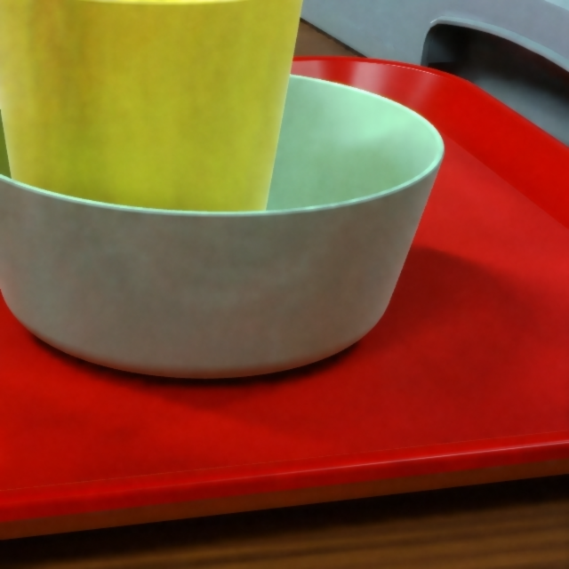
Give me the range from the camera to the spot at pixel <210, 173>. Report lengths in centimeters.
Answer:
33.6 cm
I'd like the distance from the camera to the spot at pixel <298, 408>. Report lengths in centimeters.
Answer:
33.0 cm
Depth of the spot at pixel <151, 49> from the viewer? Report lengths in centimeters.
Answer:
31.5 cm
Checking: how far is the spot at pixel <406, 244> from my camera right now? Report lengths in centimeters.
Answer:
34.7 cm
